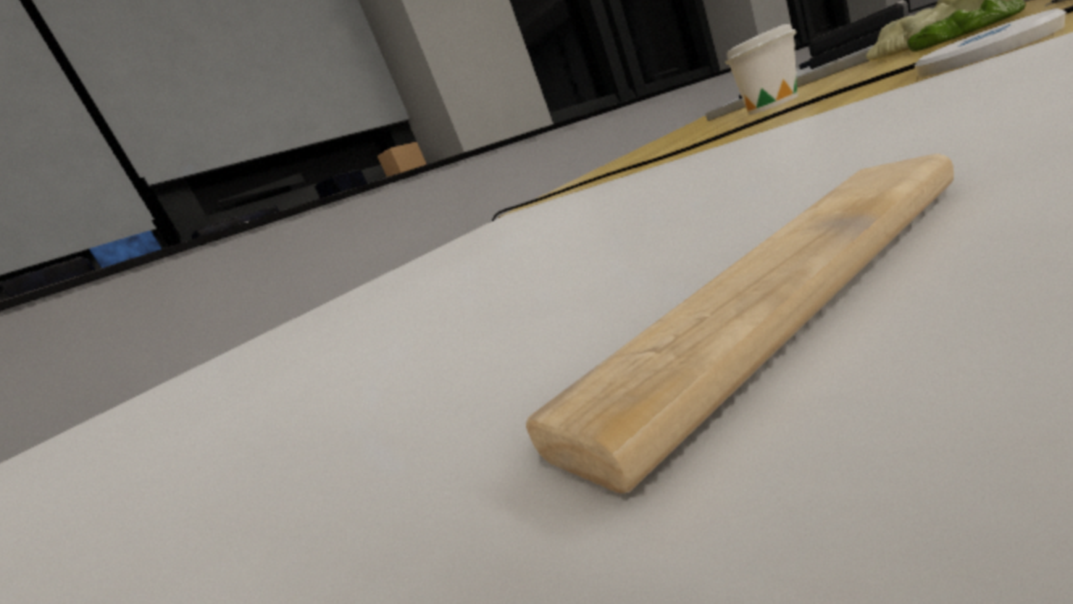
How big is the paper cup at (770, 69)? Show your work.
Real size: about 8.2 cm
Edge pixels: (756, 37), (784, 101)
Size in the image = sqrt((784 - 756)^2 + (101 - 37)^2) = 70 px
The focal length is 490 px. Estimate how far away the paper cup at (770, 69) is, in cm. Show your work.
Distance = focal length * real size / size in the image = 490 * 8.2 / 70 = 57.4 cm
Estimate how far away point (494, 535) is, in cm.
8.0
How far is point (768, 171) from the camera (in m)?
0.26
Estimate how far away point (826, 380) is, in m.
0.08
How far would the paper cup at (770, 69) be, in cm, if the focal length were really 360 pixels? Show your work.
Distance = focal length * real size / size in the image = 360 * 8.2 / 70 = 42.2 cm
